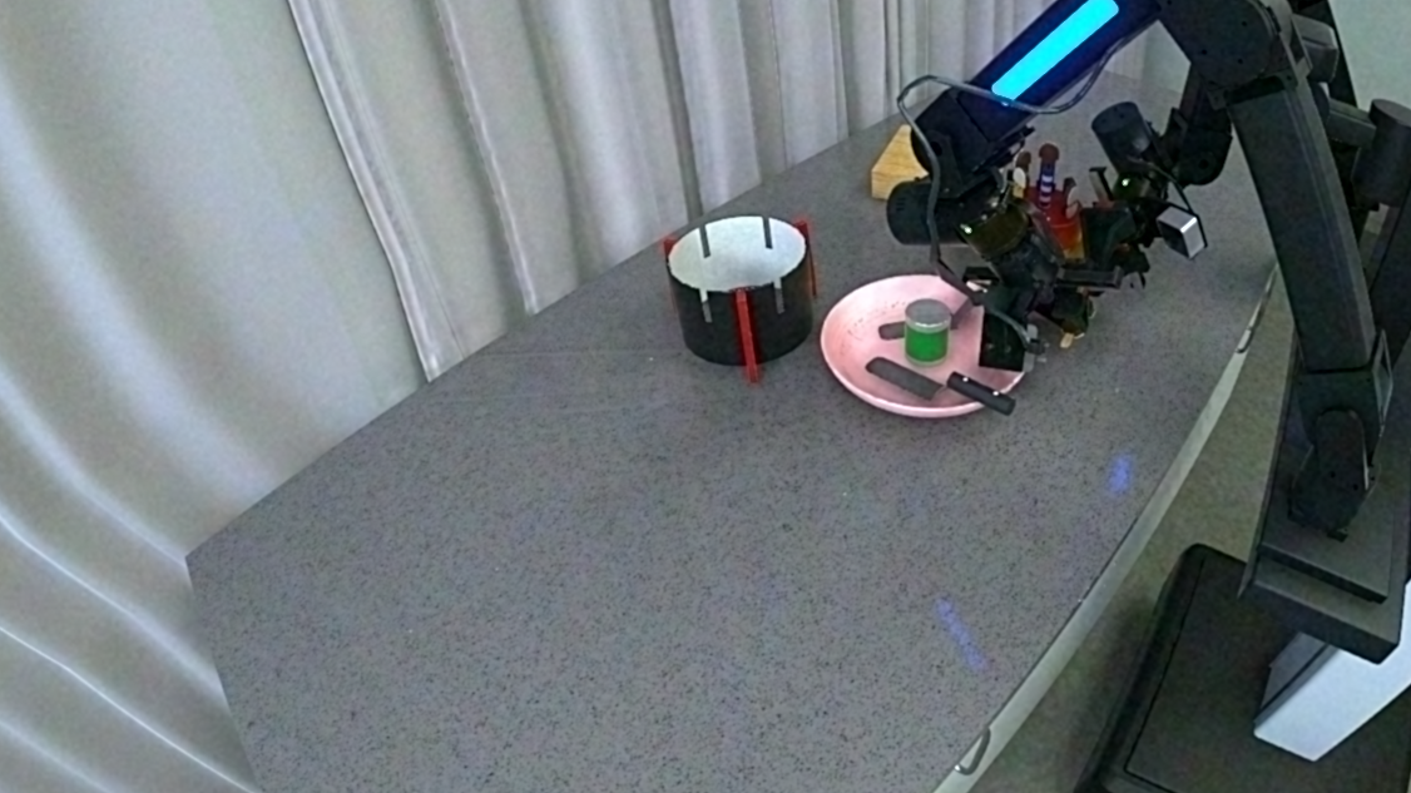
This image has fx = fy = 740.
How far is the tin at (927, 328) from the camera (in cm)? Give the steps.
Real size ≈ 7.4 cm
Endpoints: (927, 298), (927, 367)
Size in the image = 367 - 298 = 69 px
Distance from the camera = focal length * real size / size in the image = 740 * 7.4 / 69 = 79.4 cm
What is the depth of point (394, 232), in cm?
78.9
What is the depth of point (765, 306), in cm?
75.9
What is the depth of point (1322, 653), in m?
0.74
